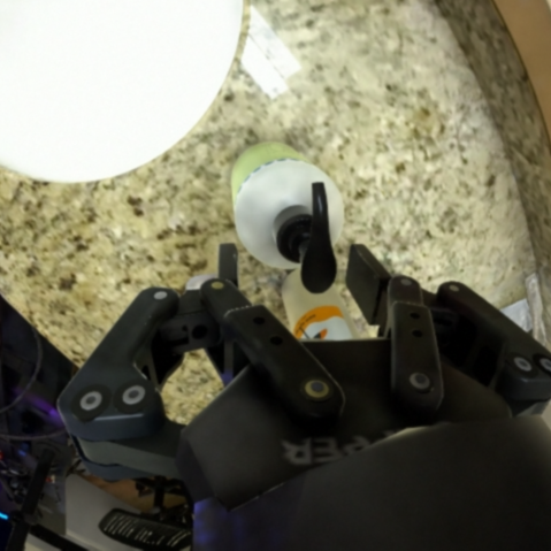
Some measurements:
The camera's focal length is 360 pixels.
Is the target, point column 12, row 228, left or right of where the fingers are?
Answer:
left
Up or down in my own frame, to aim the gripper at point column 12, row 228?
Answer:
down
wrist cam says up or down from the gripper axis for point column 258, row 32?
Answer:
up
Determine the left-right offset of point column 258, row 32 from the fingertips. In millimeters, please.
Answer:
3 millimetres to the left
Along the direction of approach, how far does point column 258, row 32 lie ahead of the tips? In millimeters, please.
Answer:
163 millimetres
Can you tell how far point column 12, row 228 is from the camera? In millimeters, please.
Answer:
329 millimetres
